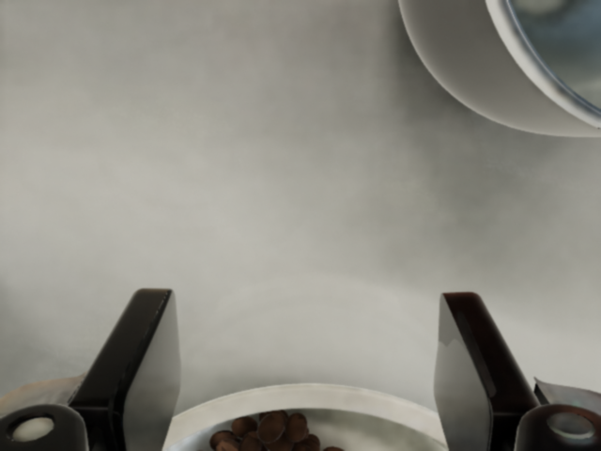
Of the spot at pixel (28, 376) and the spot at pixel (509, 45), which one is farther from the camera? spot at pixel (28, 376)
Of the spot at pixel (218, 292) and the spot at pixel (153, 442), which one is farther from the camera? spot at pixel (218, 292)
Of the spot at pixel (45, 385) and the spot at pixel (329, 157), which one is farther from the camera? spot at pixel (329, 157)
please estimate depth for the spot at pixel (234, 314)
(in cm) 24.3
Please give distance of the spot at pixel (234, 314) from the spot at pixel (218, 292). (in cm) 1.0
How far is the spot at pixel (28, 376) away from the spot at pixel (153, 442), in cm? 16.6
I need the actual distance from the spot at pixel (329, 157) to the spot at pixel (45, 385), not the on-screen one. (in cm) 14.7
